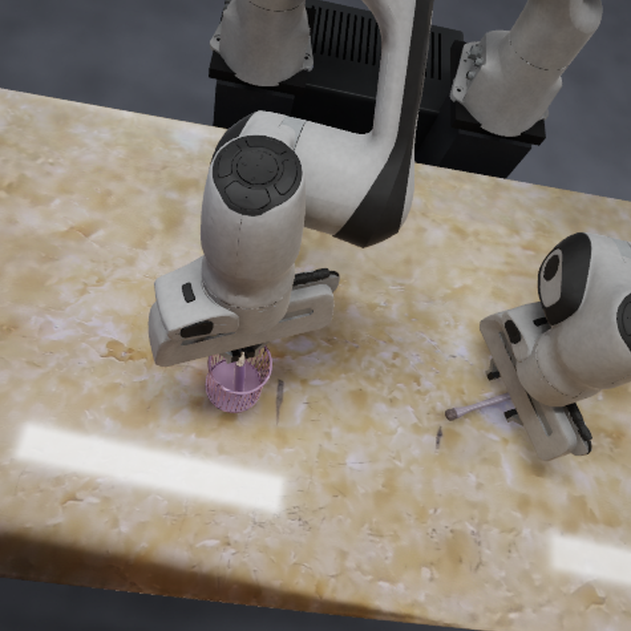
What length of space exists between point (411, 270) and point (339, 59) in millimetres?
549

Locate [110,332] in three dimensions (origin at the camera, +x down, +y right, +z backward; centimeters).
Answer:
(2.4, -28.3, -77.8)

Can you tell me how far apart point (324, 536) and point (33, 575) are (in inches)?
13.68

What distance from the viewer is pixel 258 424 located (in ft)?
2.540

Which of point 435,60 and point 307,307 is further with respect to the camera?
point 435,60

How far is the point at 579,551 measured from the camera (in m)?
0.803

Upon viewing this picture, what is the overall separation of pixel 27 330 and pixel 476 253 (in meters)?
0.694

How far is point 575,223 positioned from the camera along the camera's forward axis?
3.373 ft

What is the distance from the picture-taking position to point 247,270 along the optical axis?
468mm

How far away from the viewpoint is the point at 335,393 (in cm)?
81.4

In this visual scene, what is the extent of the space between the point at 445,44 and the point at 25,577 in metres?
1.259

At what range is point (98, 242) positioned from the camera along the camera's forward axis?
2.710 feet

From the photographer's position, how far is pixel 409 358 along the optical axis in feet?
2.823

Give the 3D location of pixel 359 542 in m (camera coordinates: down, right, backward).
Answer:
(0.287, 0.054, -0.745)

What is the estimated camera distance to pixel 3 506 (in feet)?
2.196

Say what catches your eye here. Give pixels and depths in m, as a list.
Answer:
- pink ribbed holder (253, 383): 0.792 m

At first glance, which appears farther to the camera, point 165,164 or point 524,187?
point 524,187

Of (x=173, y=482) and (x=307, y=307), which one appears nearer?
(x=307, y=307)
